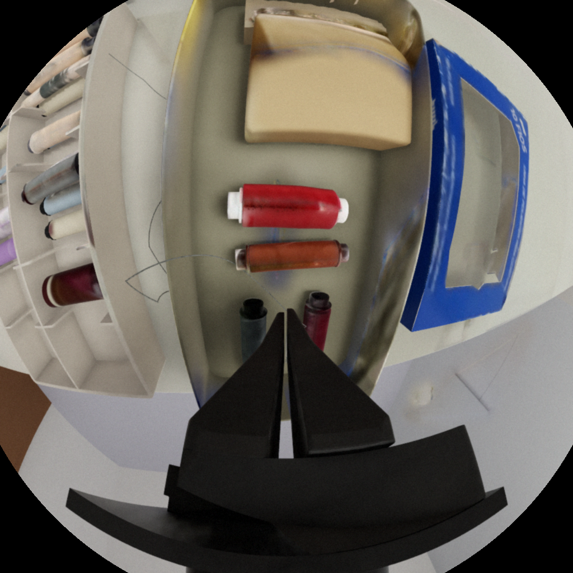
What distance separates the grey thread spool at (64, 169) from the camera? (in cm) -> It's 5.9 centimetres away.
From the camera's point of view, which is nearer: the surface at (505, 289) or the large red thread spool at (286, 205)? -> The nearer one is the large red thread spool at (286, 205).
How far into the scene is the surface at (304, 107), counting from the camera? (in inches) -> 2.9 inches from the camera.
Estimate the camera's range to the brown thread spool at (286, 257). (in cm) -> 11.1 centimetres or so.
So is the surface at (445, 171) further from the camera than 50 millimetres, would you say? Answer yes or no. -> yes
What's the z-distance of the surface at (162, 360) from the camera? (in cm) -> 13.5 centimetres or so.
